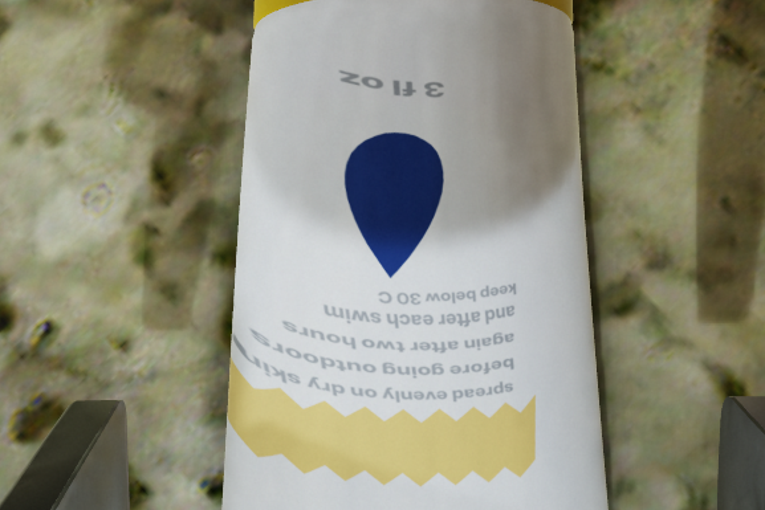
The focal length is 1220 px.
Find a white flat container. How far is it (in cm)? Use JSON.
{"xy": [409, 374], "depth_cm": 15.0}
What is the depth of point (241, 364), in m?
0.157
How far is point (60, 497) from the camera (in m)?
0.116
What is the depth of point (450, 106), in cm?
15.0
